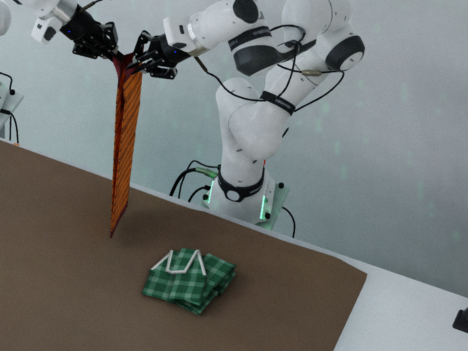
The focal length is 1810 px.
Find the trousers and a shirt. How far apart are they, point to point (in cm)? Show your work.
Trousers: pixel (120, 158), depth ≈ 437.3 cm
Shirt: pixel (183, 269), depth ≈ 448.2 cm
Difference in the image plane ≈ 30.5 cm
Depth difference = 448.2 - 437.3 = 10.9 cm
Total distance = √(difference in the image plane² + depth difference²) = √(30.5² + 10.9²) = 32.4 cm
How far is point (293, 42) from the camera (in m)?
4.18
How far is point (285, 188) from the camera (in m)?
4.96
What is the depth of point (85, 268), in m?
4.50
